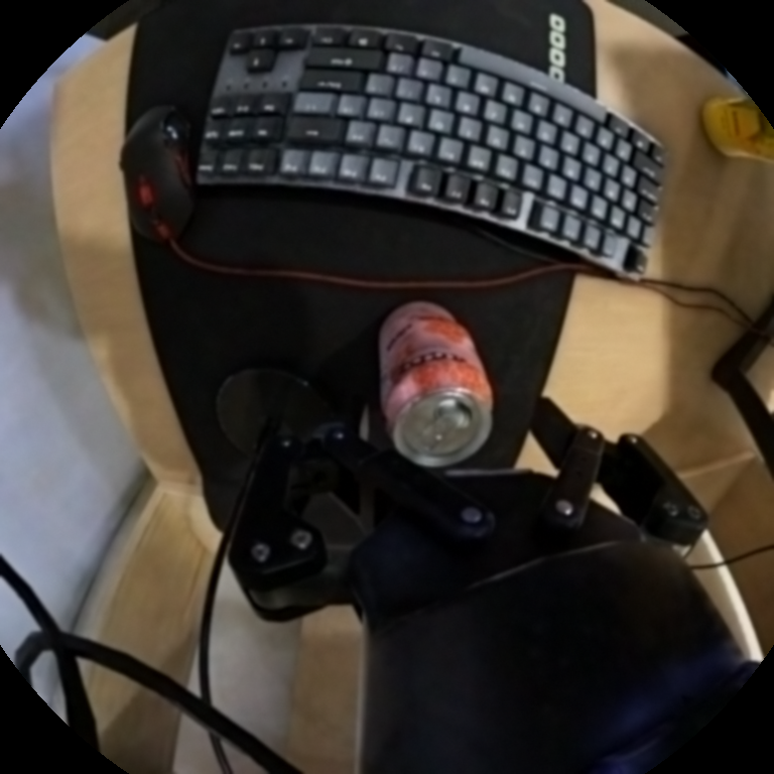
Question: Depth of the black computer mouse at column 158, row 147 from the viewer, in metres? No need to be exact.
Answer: 0.14 metres.

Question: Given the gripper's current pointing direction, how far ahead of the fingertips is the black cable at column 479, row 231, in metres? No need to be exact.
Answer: 0.09 metres.

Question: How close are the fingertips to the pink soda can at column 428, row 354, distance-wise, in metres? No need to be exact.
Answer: 0.03 metres.

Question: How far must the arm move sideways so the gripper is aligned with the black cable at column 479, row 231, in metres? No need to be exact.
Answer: Right 0.03 metres.

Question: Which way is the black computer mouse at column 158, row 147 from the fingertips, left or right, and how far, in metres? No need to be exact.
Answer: Left 0.20 metres.

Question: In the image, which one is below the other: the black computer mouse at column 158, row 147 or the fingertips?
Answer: The fingertips.

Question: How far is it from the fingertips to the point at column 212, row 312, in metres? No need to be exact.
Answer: 0.22 metres.

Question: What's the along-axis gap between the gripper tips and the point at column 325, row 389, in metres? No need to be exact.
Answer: 0.12 metres.

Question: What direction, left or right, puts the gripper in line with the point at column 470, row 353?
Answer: Right.

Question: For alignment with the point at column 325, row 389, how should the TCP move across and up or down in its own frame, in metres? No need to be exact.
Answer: Left 0.09 metres / down 0.05 metres.

